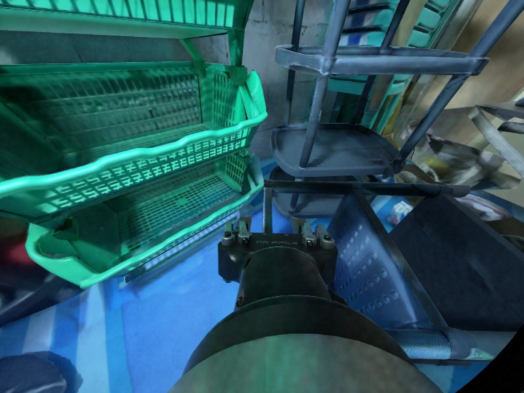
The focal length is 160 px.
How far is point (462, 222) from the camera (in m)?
0.294
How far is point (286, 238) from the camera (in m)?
0.134
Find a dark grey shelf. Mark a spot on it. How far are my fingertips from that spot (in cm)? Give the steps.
Where the fingertips would meet: pixel (271, 217), depth ≈ 23.7 cm
Dark grey shelf: pixel (342, 157), depth ≈ 53.4 cm
Forward = object depth - fingertip depth = 53.4 - 23.7 = 29.7 cm
Right of the fingertips ≈ 26.4 cm
Down from the fingertips ≈ -16.6 cm
Distance = √(forward² + right² + down²) = √(29.7² + 26.4² + (-16.6)²) = 43.1 cm
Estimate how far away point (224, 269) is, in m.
0.114
